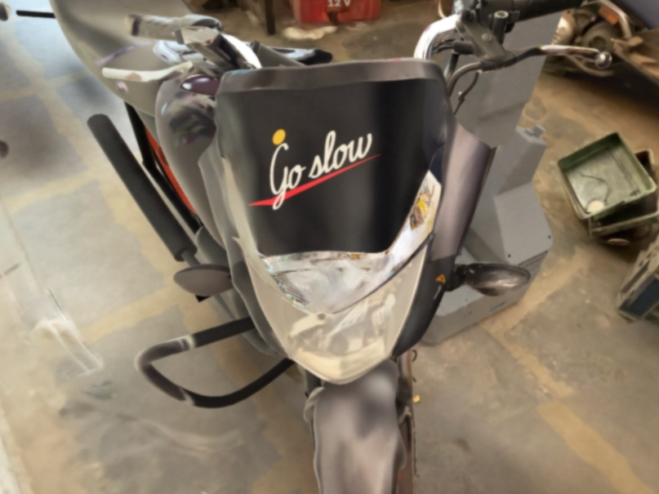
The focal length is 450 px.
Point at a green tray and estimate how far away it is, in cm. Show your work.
Pixel: (616, 176)
Opposite edges: (568, 194), (637, 159)
Apparent size = √((637 − 568)² + (194 − 159)²) = 77 px
Real size ≈ 35.7 cm
Distance = focal length × real size ÷ apparent size = 450 × 35.7 ÷ 77 = 208.6 cm
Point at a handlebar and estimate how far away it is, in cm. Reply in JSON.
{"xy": [481, 26], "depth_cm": 64.0}
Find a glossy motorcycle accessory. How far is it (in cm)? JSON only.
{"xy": [468, 277], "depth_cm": 68.7}
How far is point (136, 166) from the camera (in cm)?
160.5
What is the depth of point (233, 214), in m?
0.625
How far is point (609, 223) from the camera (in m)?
2.104
